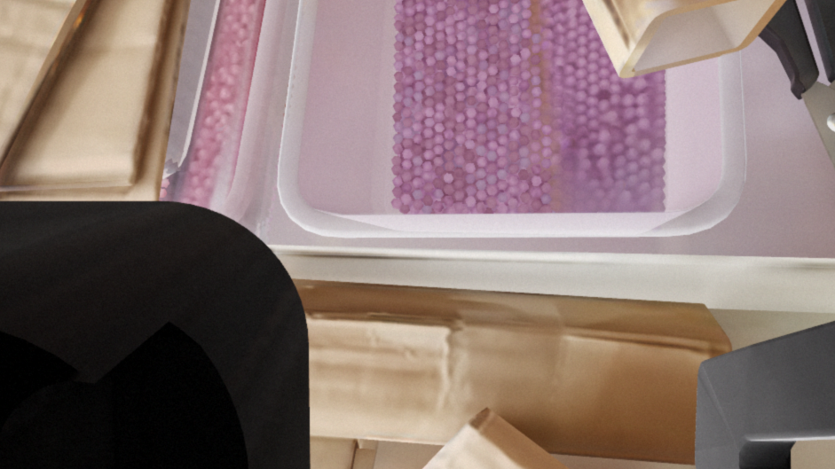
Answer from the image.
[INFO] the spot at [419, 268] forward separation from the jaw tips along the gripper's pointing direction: 0.136 m
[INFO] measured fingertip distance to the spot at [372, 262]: 0.136 m
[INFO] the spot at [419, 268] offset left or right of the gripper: right by 0.012 m
